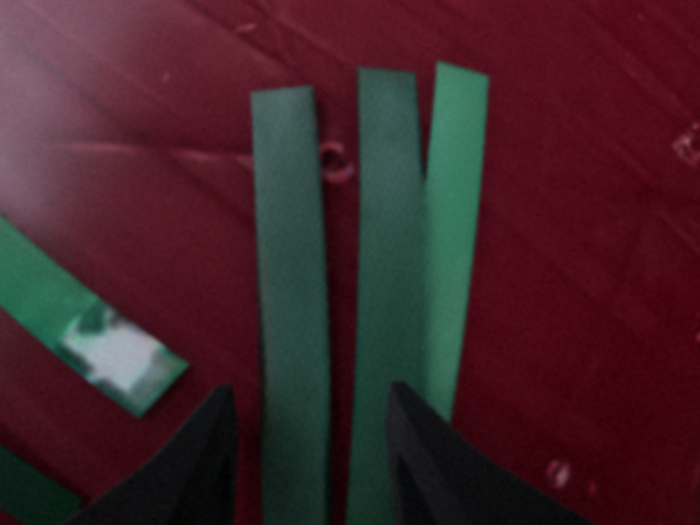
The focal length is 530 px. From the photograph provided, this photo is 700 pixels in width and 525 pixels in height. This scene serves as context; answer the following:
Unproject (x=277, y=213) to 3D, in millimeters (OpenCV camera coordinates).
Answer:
(-17, -11, 121)

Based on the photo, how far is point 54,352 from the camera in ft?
0.347

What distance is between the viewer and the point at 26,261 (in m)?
0.107

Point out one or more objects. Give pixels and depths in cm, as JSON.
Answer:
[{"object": "green strip", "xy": [301, 201], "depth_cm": 12.2}]

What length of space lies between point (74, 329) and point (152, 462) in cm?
5.4

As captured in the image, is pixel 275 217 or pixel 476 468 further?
pixel 275 217

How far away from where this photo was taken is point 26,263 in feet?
0.351

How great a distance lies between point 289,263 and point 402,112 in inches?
1.93

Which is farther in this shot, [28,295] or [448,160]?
[448,160]

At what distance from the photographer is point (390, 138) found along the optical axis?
12.9 cm

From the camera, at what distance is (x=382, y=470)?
0.118 metres

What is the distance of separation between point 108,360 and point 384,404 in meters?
0.064

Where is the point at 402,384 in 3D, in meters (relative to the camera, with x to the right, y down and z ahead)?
(0.011, 0.024, 0.102)

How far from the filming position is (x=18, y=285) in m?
0.106

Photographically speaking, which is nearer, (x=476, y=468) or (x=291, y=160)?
(x=476, y=468)

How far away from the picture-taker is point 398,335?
12.3 cm

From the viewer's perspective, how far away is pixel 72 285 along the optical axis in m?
0.109
